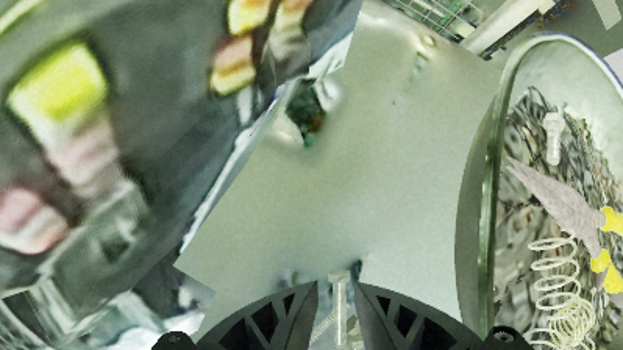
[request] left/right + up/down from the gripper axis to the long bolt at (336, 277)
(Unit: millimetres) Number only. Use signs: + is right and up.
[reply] 1, 10
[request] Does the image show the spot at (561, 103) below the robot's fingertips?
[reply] no
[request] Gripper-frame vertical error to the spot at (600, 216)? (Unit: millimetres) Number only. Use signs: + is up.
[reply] 30
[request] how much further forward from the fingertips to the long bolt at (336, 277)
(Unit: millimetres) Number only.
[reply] 6
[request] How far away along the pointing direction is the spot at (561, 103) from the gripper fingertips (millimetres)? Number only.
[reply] 69
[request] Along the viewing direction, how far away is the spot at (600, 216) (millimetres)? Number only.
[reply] 125
